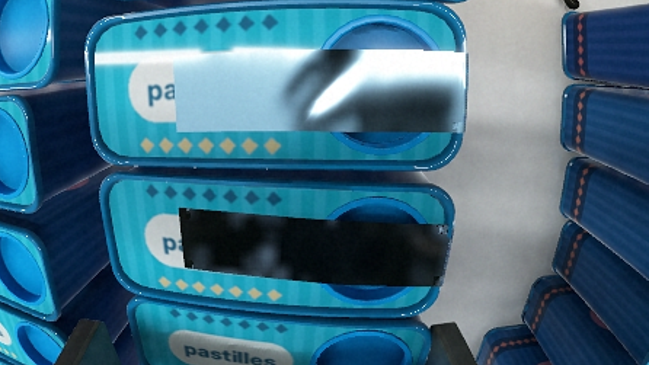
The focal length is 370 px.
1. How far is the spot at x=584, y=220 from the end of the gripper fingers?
15.4 cm
